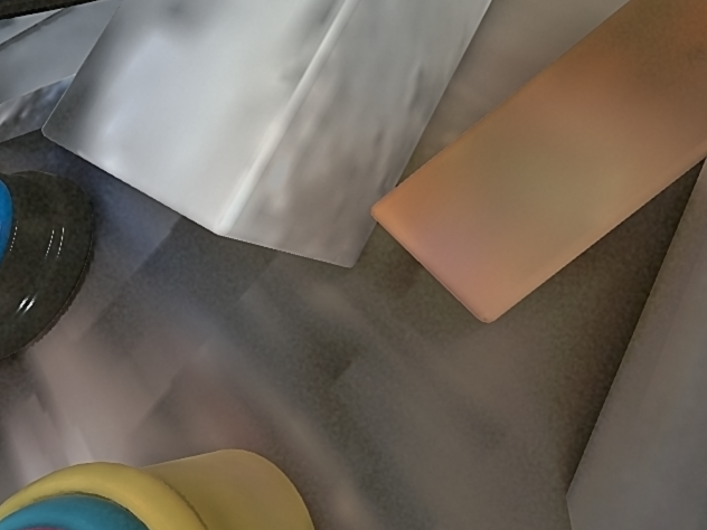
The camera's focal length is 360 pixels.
Taking point [175, 359] as the closer one, how much farther is point [49, 186]? Reply in plain English.

2.5 centimetres behind.

Compute the depth of the orange-brown brick @ [571, 122] in camera coordinates. Reply in plain English.

About 6.8 centimetres from the camera.

Point [90, 48] nearer to the lens than point [191, 397]? Return a boolean.

False

